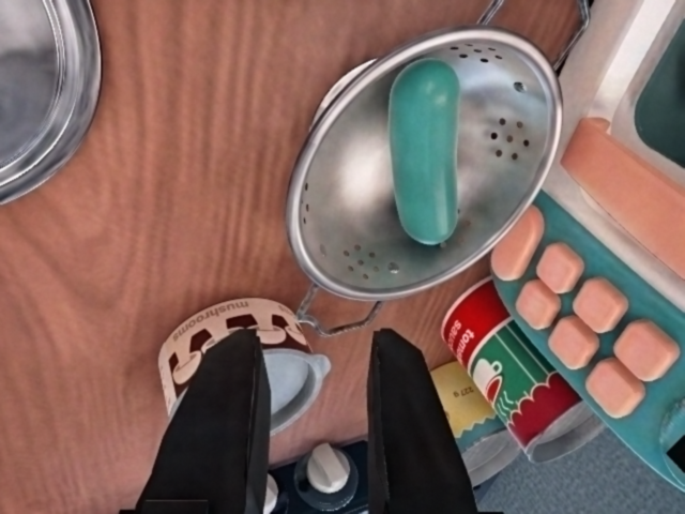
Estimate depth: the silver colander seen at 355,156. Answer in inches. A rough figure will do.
Its depth is about 7 in.
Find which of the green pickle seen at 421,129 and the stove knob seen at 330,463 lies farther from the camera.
I think the stove knob.
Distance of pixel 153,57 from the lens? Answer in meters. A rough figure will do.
It's roughly 0.14 m from the lens.
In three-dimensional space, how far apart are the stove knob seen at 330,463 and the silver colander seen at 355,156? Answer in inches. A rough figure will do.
My estimate is 8 in.
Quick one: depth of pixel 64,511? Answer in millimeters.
That's 265 mm.
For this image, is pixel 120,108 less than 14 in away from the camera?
Yes.
